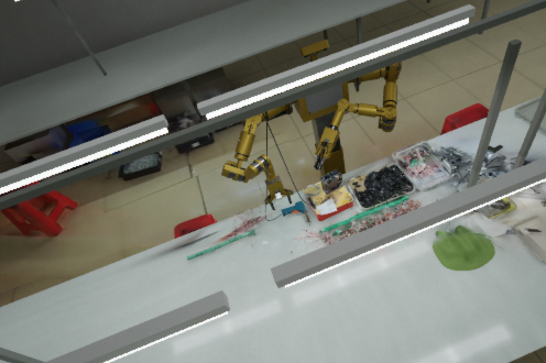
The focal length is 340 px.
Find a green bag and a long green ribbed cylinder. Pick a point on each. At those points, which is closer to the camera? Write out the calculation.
Green bag: pixel (463, 244), depth ~ 173.4 cm
Long green ribbed cylinder: pixel (375, 210), depth ~ 198.6 cm
Depths: 173.4 < 198.6
Closer to the camera: green bag
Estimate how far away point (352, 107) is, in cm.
197.3
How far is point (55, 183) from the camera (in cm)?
116.4
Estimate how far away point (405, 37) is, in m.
1.347
